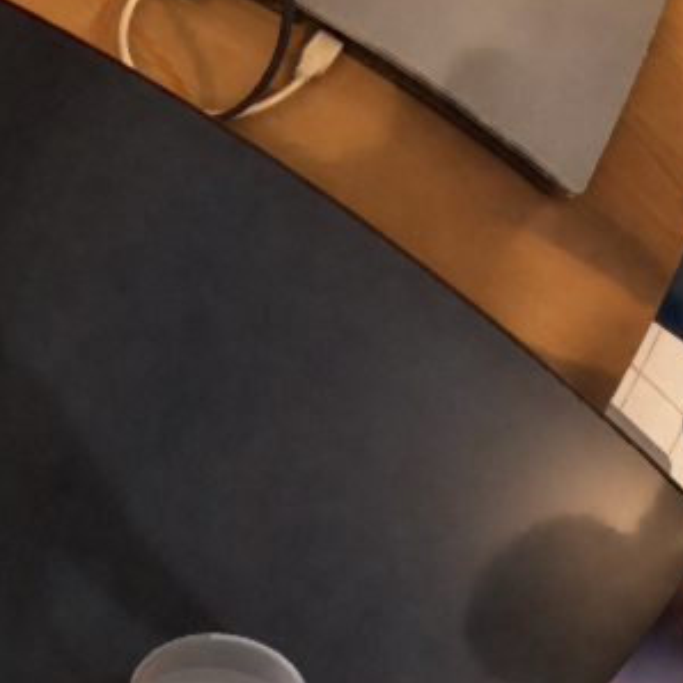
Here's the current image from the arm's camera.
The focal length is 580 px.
Can you tell if pixel (212,503) is more than 7 cm away from the camera? Answer: yes
Can you tell if pixel (668,594) is more than 30 cm away from the camera? Answer: no
Can you tell if pixel (615,317) is more than 60 cm away from the camera? Answer: no
Can you tell if pixel (83,209) is more than 20 cm away from the camera? Answer: no
Can you tell if pixel (661,539) is more than 20 cm away from the camera? Answer: no
Can you tell if pixel (356,136) is more than 20 cm away from the camera? Answer: yes
What's the camera depth reading for pixel (289,503)? Answer: approx. 9.7 cm
Measure pixel (289,503) to pixel (212,503), straight line. Answer: approx. 1.3 cm
